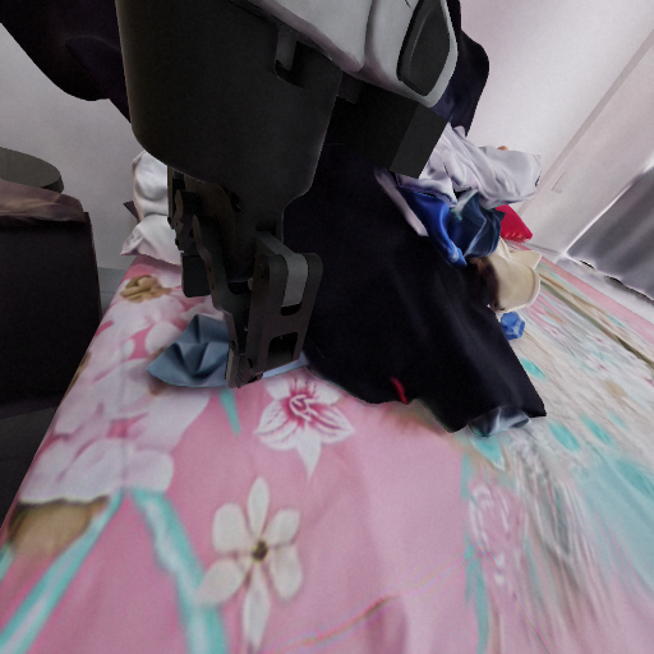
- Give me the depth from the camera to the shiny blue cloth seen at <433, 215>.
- About 11.1 inches
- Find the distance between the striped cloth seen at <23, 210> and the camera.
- About 15.6 inches
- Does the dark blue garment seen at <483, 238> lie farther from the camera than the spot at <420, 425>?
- Yes
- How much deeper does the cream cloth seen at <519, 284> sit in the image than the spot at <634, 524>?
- About 4.5 inches
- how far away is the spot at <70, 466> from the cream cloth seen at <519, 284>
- About 18.3 inches
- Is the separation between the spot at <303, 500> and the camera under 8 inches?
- Yes
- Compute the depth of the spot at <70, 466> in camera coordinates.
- About 5.0 inches
